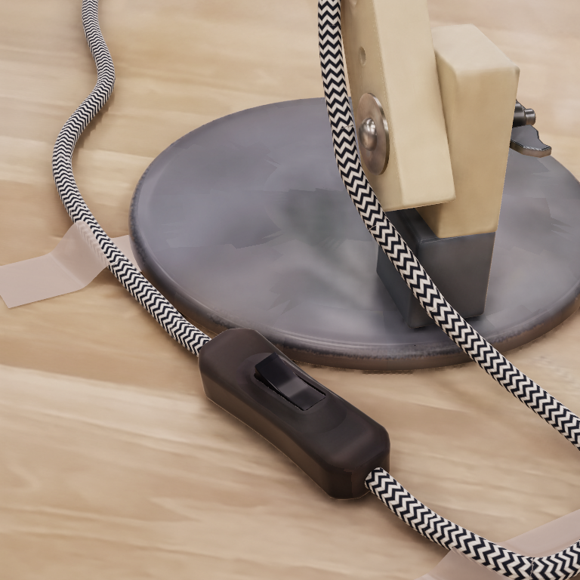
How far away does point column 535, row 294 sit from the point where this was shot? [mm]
449 mm
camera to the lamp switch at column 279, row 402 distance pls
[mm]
389 mm
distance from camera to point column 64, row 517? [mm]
378 mm
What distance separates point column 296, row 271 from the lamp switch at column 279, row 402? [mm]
71 mm
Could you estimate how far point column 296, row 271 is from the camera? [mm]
451 mm
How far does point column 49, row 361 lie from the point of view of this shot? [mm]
429 mm
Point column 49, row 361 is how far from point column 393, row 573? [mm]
121 mm
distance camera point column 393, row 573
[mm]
367 mm
